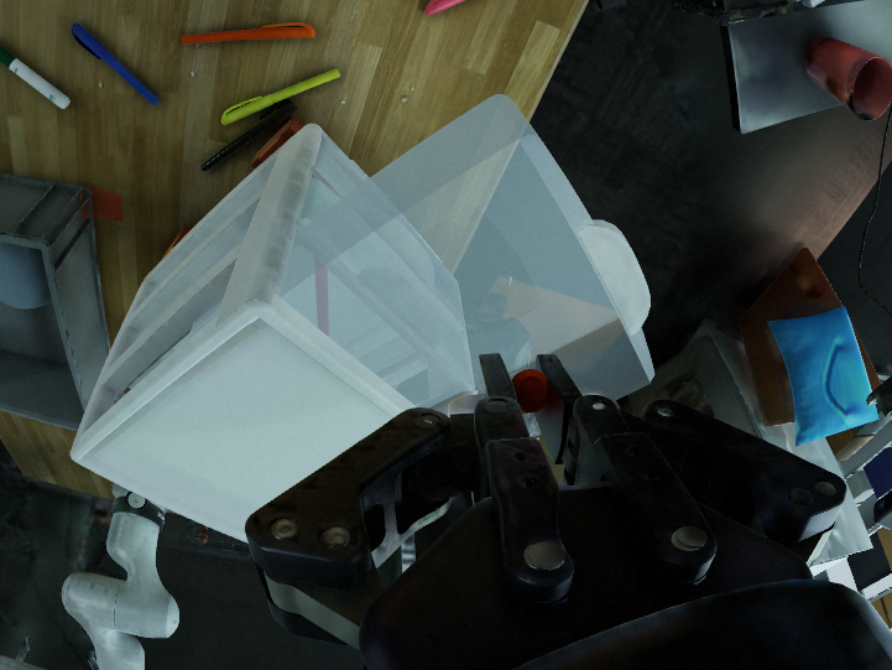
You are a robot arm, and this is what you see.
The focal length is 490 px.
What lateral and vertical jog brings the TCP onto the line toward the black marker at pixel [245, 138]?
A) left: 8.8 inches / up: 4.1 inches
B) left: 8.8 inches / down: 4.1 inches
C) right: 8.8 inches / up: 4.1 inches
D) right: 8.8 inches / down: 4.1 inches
A
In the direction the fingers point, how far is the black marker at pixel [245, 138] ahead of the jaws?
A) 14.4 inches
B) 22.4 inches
A
